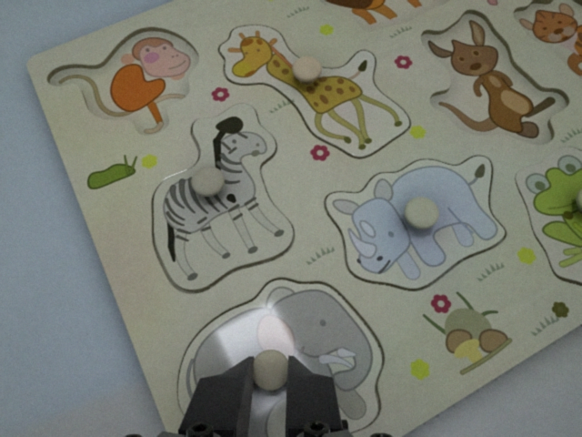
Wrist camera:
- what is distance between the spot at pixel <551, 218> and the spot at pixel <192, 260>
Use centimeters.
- about 13.9 centimeters
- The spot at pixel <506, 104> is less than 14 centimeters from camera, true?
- no
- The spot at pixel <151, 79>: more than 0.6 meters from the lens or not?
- no
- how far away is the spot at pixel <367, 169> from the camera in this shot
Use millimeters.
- about 202 millimeters
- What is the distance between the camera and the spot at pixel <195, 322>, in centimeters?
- about 17.7 centimeters
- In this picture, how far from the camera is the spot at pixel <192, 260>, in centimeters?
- about 18.6 centimeters
